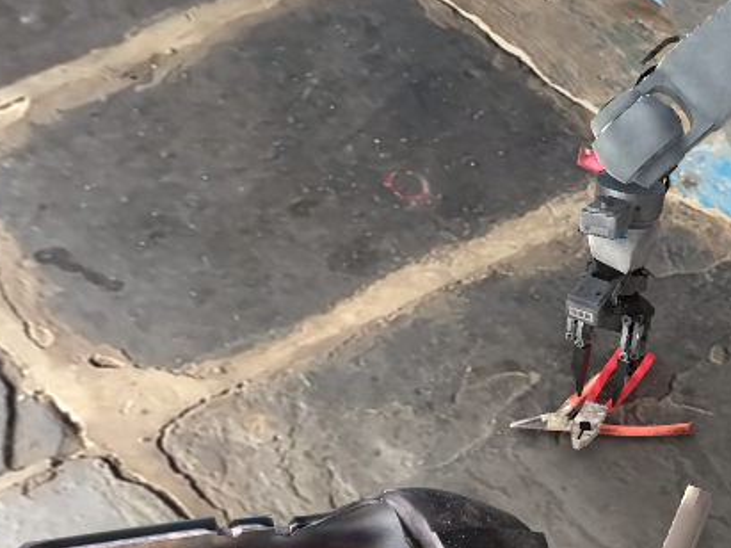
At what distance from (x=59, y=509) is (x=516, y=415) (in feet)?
1.693

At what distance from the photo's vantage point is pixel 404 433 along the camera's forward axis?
313.5 centimetres

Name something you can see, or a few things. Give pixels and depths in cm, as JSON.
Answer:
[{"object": "pliers", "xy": [584, 427], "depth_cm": 308.6}]

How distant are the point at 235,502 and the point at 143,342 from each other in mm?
296

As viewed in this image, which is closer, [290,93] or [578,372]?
[578,372]

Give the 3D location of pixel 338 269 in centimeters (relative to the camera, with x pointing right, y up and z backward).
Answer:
(-3.2, 0.5, -335.9)

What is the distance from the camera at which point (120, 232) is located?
11.284 feet

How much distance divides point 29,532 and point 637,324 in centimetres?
69.4

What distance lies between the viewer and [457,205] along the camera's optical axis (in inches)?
135.34

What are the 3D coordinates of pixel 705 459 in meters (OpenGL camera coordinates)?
(0.370, -0.202, -3.072)

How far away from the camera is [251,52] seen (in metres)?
3.710

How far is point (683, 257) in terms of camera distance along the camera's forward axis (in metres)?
3.336

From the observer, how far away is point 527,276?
10.916ft

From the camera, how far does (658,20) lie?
12.166 ft

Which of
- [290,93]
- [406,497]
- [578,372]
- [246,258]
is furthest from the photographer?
[290,93]

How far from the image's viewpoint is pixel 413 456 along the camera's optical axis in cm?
310.6

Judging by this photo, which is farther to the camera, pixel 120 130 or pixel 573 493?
pixel 120 130

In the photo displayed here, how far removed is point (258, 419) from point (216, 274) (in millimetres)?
262
